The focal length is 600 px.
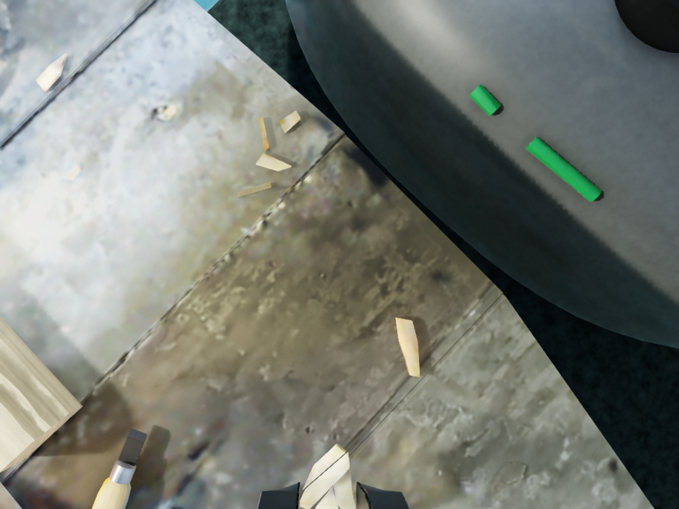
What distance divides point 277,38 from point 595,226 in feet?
1.110

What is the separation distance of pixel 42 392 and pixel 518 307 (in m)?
0.399

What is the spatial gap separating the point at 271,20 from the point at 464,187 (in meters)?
0.276

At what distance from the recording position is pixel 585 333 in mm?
530

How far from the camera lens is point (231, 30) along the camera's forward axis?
1.743 feet

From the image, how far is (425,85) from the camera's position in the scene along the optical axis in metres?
0.316

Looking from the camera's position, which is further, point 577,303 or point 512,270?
point 512,270

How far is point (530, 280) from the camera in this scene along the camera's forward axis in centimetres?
41.6

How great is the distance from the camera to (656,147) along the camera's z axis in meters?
0.284

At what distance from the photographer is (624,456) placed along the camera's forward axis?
521 millimetres

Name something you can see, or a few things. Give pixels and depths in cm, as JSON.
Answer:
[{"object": "wood chip", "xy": [54, 67], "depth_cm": 25.9}, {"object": "chisel", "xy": [126, 466], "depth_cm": 24.3}]

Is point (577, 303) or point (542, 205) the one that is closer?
point (542, 205)

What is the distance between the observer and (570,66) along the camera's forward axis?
284 millimetres

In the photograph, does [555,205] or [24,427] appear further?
[555,205]

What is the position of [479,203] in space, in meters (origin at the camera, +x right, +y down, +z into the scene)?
(0.083, -0.031, 0.359)

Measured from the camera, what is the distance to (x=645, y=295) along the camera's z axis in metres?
0.329

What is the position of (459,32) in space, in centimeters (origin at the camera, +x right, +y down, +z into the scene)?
(5.8, -10.7, 29.3)
